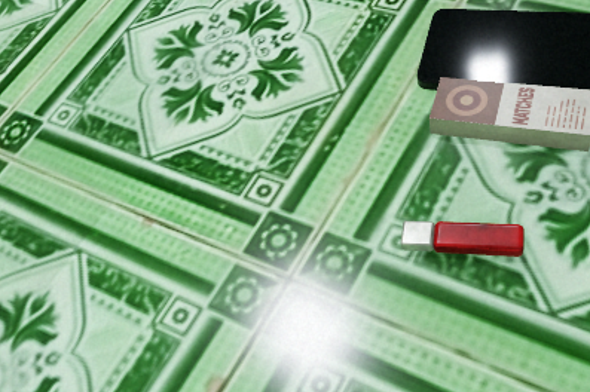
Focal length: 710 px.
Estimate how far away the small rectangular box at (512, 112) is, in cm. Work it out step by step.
Real size ≈ 5.7 cm
Endpoints: (509, 142), (516, 83)
Size in pixels = sqrt((516 - 509)^2 + (142 - 83)^2) = 59 px
Distance = focal length * real size / size in pixels = 710 * 5.7 / 59 = 68.6 cm
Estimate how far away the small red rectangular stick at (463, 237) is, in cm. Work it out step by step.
Real size ≈ 10.2 cm
Endpoints: (401, 234), (524, 241)
Size in pixels = sqrt((524 - 401)^2 + (241 - 234)^2) = 123 px
Distance = focal length * real size / size in pixels = 710 * 10.2 / 123 = 58.9 cm
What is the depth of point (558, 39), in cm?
70.5
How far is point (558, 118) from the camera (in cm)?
64.1
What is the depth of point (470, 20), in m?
0.746
